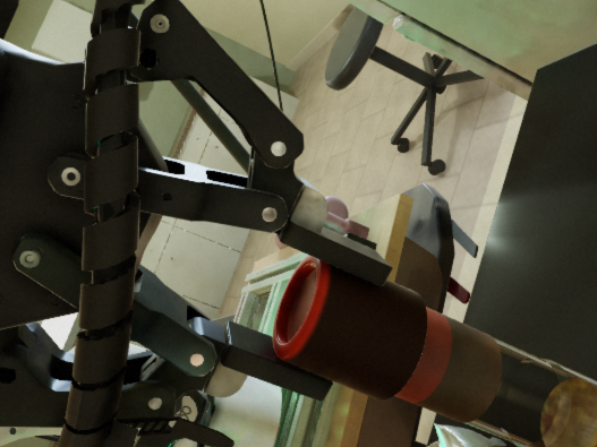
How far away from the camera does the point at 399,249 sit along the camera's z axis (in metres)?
0.778

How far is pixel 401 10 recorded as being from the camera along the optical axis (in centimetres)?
80.7

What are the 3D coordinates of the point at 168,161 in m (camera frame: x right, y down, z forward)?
(-0.042, -0.020, 0.206)

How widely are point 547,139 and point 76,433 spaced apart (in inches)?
18.72

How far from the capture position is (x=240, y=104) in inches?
7.09

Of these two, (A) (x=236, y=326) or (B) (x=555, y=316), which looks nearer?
(A) (x=236, y=326)

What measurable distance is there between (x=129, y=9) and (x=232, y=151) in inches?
38.72

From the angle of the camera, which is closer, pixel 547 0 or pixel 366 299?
pixel 366 299

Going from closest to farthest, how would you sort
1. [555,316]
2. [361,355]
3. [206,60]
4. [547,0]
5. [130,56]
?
[130,56] < [206,60] < [361,355] < [555,316] < [547,0]

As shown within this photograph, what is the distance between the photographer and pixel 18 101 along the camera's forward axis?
0.172 metres

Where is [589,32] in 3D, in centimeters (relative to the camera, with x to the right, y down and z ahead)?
(32.3, -21.3, 71.7)

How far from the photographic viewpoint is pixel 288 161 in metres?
0.186

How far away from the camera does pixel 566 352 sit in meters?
0.426

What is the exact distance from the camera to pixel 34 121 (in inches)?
6.84

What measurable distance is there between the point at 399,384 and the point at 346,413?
0.528 meters

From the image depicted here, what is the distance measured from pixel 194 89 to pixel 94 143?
986mm

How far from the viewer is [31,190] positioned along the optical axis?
178 millimetres
